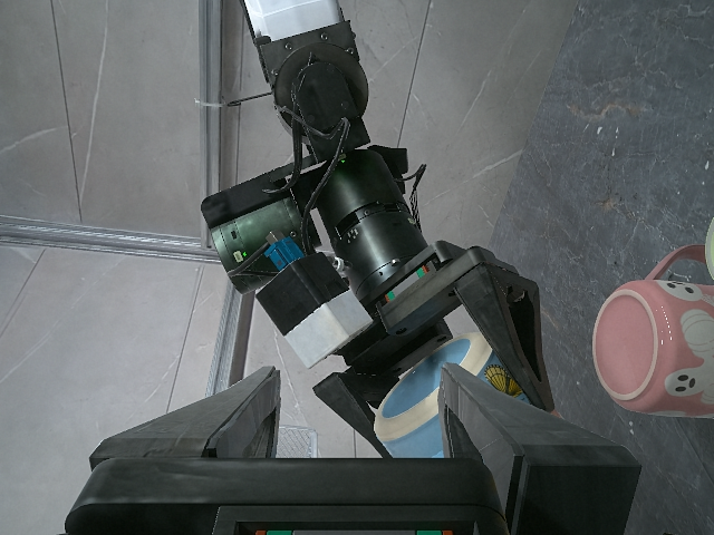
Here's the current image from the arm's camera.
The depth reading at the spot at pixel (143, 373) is 84 centimetres.
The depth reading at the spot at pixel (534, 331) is 33 centimetres.
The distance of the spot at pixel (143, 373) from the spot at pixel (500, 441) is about 80 centimetres.
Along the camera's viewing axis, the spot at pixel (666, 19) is 58 centimetres out.
